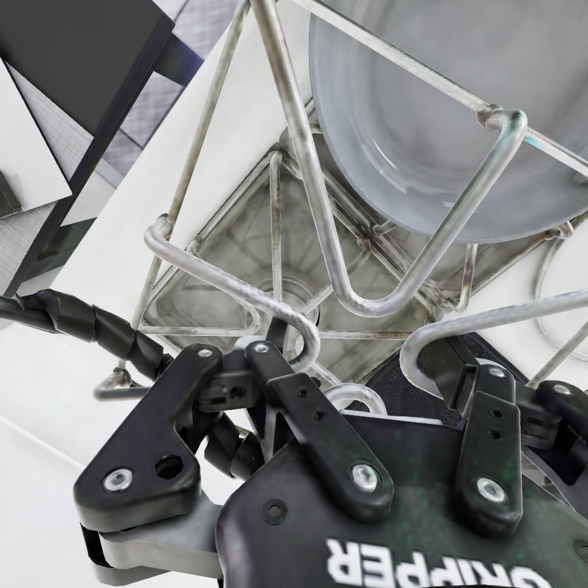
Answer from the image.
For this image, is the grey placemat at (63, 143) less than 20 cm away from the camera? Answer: no
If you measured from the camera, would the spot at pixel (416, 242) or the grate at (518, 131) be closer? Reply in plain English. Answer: Looking at the spot at pixel (416, 242) and the grate at (518, 131), what sits nearer the lens is the grate at (518, 131).
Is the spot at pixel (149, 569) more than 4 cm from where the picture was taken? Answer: yes
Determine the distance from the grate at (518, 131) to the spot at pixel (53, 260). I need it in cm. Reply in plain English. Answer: From the grate at (518, 131) to the spot at pixel (53, 260) it is 73.9 cm.
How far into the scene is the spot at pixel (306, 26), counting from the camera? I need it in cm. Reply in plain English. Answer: The spot at pixel (306, 26) is at a depth of 23.1 cm.
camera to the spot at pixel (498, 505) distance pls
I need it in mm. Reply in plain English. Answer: The spot at pixel (498, 505) has a depth from the camera of 64 mm.
